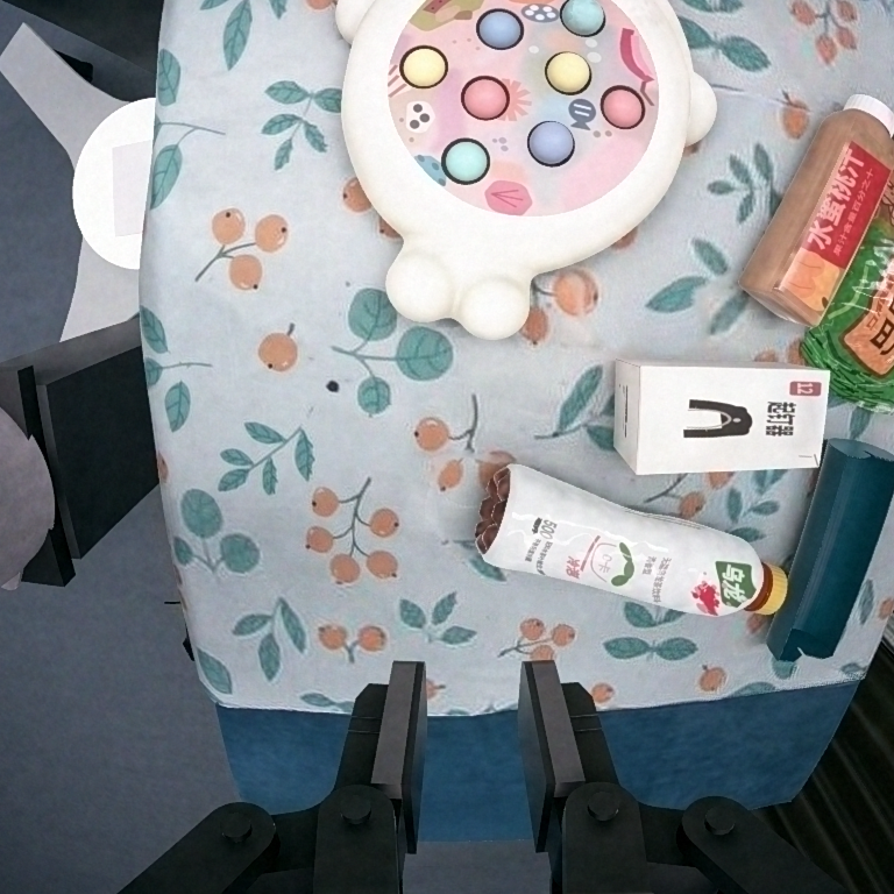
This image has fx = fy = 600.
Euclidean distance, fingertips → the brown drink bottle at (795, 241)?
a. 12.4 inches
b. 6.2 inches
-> a. 12.4 inches
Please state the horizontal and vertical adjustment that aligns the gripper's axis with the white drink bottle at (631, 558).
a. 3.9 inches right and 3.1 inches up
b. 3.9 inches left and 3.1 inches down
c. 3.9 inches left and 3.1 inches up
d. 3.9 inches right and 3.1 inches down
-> d. 3.9 inches right and 3.1 inches down
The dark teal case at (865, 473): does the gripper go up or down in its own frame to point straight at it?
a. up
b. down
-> b. down
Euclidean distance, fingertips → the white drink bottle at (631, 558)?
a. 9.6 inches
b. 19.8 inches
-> a. 9.6 inches
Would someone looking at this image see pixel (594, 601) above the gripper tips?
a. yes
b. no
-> a. yes
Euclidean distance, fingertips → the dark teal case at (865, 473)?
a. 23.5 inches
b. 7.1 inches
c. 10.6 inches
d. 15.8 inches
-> d. 15.8 inches
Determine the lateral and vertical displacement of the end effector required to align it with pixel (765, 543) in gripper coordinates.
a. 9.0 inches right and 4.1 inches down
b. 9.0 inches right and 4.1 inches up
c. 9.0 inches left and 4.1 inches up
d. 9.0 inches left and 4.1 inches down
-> a. 9.0 inches right and 4.1 inches down
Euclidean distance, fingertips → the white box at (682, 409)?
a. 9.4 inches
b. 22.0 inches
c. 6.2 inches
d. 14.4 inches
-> a. 9.4 inches
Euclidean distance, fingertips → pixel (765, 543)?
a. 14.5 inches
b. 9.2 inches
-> a. 14.5 inches
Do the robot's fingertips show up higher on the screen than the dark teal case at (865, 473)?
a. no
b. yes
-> a. no
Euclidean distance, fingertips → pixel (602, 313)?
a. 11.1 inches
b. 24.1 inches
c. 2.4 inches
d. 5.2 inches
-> a. 11.1 inches
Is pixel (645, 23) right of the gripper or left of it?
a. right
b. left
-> a. right
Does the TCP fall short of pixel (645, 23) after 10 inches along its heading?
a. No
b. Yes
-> a. No
